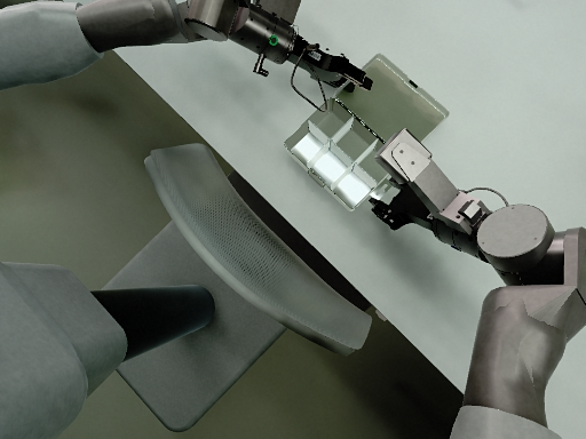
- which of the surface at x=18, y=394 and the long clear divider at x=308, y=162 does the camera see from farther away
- The long clear divider at x=308, y=162.
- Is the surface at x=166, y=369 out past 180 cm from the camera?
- No.
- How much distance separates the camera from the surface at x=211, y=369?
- 113.7 cm.
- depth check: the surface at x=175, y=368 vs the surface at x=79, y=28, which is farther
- The surface at x=175, y=368.
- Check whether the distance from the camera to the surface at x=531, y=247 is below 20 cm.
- No.
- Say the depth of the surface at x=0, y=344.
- 32.0 cm.
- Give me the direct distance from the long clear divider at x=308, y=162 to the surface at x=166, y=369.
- 81.6 cm.
